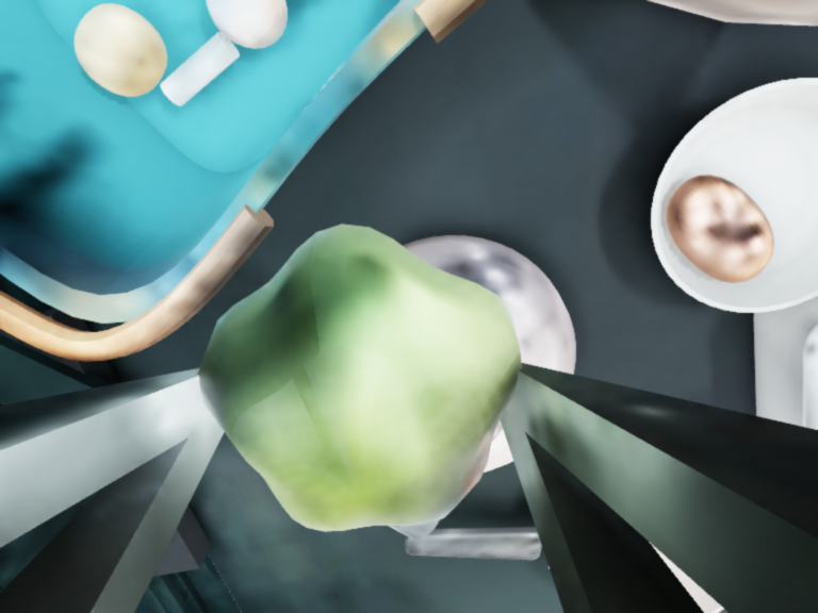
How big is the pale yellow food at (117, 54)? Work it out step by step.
Real span ≈ 3.4 cm
Edges: (98, 84), (142, 17)
Span in pixels = √((142 − 98)² + (84 − 17)²) = 80 px
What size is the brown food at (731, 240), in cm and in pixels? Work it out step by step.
Real span ≈ 5.5 cm
Edges: (678, 187), (762, 271)
Span in pixels = √((762 − 678)² + (271 − 187)²) = 119 px
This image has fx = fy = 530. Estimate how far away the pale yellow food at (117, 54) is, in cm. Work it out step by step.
Distance = focal length × real span / span in pixels = 530 × 3.4 / 80 = 22.5 cm
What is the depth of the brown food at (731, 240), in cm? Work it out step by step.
Distance = focal length × real span / span in pixels = 530 × 5.5 / 119 = 24.5 cm
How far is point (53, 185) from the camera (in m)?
0.204
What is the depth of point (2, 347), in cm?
28.0
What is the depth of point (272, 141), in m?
0.258
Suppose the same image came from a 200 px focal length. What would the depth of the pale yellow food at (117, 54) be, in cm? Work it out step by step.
Distance = focal length × real span / span in pixels = 200 × 3.4 / 80 = 8.5 cm
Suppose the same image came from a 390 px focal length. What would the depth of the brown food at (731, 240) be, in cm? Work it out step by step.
Distance = focal length × real span / span in pixels = 390 × 5.5 / 119 = 18.0 cm
